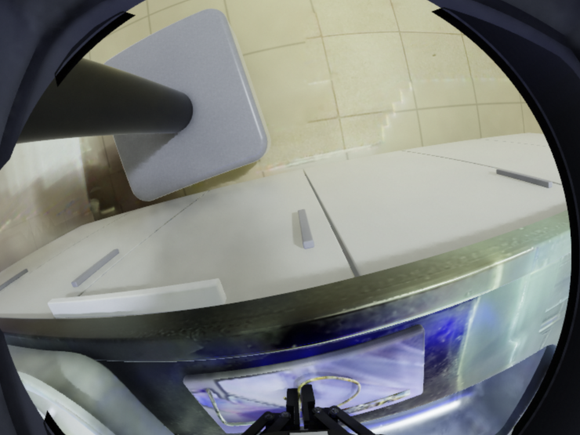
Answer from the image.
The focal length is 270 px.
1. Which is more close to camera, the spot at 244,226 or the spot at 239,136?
spot at 244,226
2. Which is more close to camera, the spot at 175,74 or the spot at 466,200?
spot at 466,200
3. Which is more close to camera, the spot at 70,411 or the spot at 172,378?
spot at 70,411
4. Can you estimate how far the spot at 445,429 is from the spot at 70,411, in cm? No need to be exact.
59
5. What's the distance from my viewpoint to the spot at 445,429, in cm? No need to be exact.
36
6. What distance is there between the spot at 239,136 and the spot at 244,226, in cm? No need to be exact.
41
